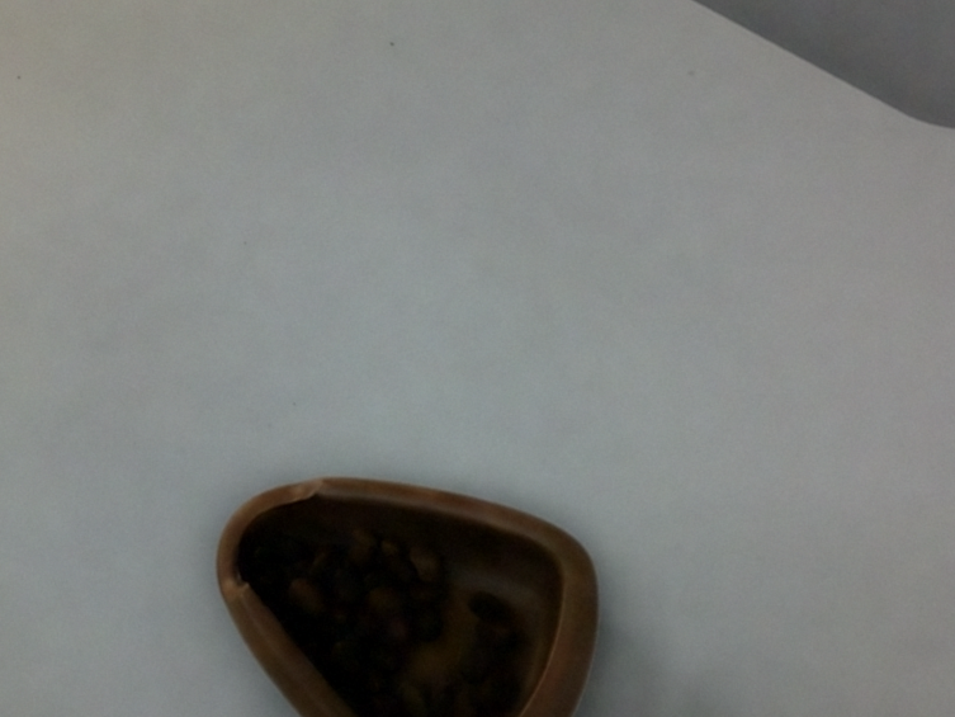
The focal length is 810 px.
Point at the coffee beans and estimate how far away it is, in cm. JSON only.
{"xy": [493, 635], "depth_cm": 20.4}
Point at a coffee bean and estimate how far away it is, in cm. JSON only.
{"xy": [495, 688], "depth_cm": 19.6}
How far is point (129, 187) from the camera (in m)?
0.29
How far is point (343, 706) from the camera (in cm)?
17.8
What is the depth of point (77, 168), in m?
0.29
